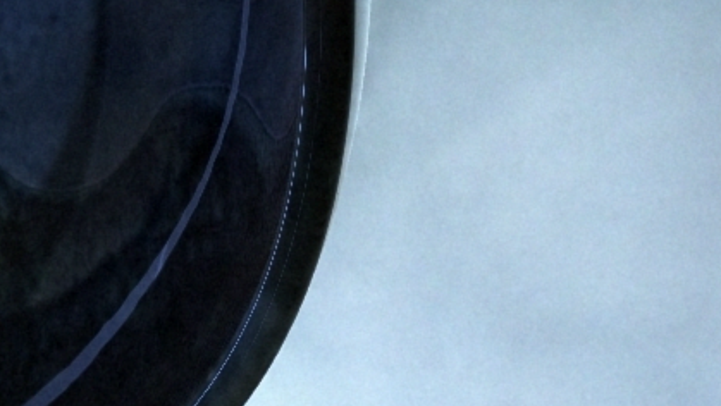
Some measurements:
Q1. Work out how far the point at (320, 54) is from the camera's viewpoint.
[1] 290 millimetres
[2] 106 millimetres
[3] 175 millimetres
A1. [2]

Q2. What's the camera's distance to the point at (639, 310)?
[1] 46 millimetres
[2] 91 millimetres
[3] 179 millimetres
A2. [3]

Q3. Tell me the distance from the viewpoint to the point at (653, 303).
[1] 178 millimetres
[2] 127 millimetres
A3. [1]

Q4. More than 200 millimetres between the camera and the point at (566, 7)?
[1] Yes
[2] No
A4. [2]

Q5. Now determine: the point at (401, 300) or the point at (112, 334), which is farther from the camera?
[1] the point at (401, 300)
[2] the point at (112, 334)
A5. [1]

